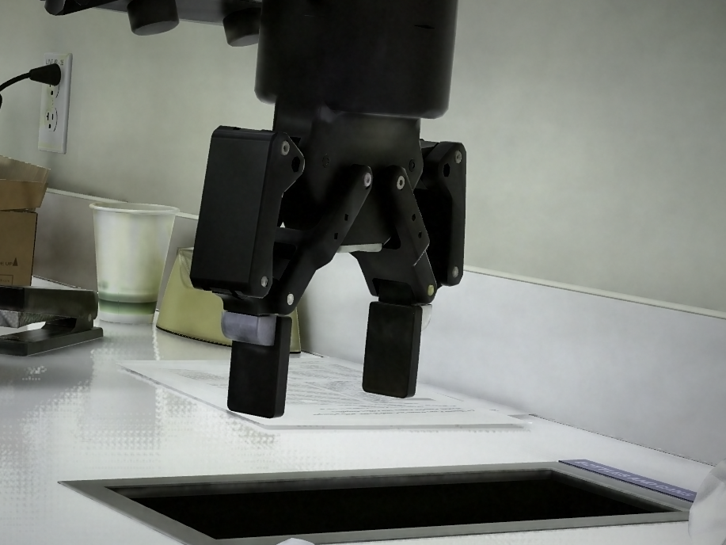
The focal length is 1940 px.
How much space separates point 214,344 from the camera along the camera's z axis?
173.1 cm

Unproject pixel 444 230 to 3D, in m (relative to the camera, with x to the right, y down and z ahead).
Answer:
(0.033, -0.017, 0.788)

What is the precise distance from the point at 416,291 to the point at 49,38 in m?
1.584

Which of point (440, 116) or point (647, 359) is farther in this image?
point (647, 359)

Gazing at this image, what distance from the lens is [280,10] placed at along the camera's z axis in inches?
27.96

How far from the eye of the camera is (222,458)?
3.876 ft

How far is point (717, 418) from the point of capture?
1.298m

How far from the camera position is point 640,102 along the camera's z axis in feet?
4.649

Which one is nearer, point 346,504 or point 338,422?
point 346,504

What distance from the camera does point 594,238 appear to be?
1457 mm

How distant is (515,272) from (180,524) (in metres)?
0.607

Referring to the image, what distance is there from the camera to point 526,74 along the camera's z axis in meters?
1.530

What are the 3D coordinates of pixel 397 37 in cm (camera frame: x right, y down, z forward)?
(1.3, -8.5, 70.0)

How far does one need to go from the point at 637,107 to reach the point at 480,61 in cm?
19.9

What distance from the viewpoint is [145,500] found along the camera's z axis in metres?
1.094

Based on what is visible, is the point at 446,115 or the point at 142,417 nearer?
the point at 142,417

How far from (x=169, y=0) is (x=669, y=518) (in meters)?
0.501
